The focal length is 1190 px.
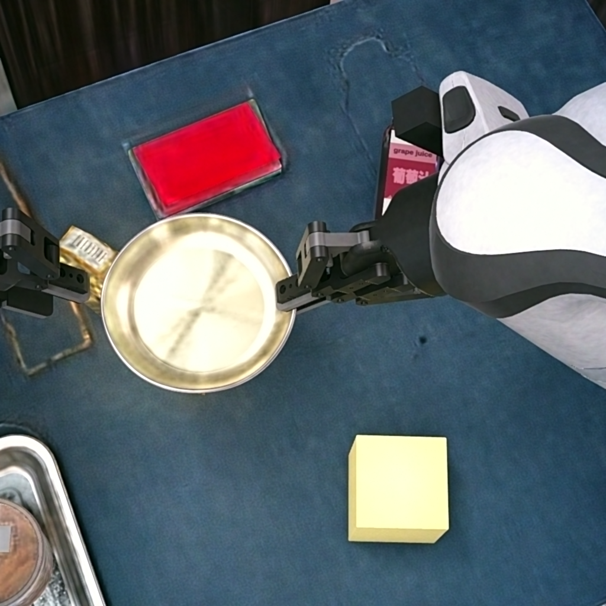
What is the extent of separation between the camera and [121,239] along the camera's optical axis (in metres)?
1.034

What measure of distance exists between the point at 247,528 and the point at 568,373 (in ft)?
0.991

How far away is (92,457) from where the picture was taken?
38.10 inches

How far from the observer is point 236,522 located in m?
0.956

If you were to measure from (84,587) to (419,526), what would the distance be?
0.260 meters

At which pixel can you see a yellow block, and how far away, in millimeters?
(417, 492), 903 millimeters

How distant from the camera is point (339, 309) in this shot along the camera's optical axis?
1.022 meters

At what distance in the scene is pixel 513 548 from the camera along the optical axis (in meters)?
0.960

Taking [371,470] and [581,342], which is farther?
[371,470]

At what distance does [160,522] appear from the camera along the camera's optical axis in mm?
953

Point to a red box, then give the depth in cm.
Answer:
[199,161], 104.6 cm

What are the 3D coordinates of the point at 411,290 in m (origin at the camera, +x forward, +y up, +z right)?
(0.824, 0.009, 0.075)

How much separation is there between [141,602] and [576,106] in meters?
0.519

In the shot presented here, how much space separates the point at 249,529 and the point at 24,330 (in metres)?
0.252

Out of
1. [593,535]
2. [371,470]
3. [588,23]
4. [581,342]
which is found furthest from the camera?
[588,23]

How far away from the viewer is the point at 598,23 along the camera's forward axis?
44.69 inches

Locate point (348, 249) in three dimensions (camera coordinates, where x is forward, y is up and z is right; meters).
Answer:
(0.757, 0.034, 0.029)

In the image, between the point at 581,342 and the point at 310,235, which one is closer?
the point at 581,342

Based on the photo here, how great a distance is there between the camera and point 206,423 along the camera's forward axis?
38.67 inches

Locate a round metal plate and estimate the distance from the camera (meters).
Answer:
(161, 302), 0.852 meters
